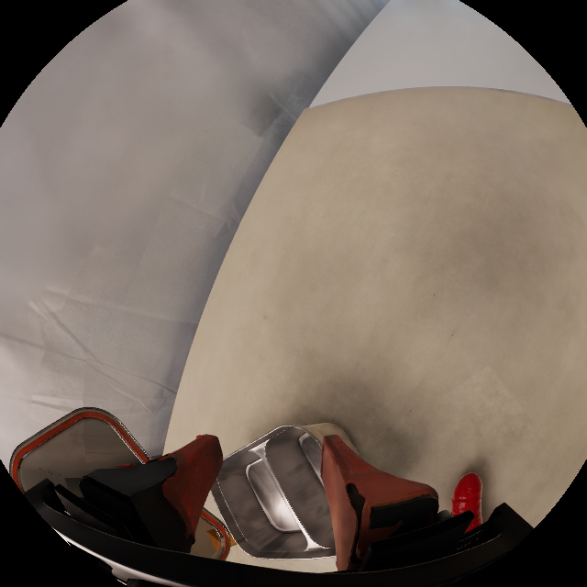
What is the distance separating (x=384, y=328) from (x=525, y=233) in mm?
180

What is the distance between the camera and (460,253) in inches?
7.21

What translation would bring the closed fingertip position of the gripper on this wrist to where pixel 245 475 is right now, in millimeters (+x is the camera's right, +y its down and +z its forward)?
(-61, 194, 173)

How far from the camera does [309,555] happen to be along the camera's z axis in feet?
0.41

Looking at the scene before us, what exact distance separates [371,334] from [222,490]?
29.9 centimetres

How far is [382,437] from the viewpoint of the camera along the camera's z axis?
0.19 meters

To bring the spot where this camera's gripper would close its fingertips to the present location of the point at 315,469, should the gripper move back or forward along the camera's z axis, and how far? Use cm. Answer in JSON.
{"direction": "forward", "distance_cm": 11.6}

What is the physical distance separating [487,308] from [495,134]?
0.23 m

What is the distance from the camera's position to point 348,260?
0.879ft

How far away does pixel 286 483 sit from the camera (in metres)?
0.19

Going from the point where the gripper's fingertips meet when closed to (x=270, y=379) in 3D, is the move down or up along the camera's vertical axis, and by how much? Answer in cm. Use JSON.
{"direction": "down", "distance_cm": 3.2}

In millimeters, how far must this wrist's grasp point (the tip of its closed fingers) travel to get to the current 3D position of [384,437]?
145

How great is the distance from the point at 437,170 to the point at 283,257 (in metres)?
0.24

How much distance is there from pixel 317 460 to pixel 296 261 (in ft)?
0.85

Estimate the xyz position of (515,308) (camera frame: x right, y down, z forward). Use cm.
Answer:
(19.5, 1.3, 13.8)

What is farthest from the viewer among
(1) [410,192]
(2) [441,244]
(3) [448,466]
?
(1) [410,192]

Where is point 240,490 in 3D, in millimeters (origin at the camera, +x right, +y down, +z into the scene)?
(-78, 290, 249)

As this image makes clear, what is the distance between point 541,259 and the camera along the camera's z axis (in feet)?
0.41

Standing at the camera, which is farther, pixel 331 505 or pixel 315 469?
pixel 315 469

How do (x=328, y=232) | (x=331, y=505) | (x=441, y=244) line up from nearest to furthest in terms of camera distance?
(x=331, y=505) < (x=441, y=244) < (x=328, y=232)

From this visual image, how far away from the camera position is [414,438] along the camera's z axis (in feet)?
0.55

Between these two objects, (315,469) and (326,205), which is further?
(326,205)

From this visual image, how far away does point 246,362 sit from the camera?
33.7 cm

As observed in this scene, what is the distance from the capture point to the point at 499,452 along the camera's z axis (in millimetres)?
109

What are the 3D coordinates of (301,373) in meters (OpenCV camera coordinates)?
(0.009, 0.097, 0.269)

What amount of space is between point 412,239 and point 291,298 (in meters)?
0.17

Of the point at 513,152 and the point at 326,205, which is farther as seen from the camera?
the point at 326,205
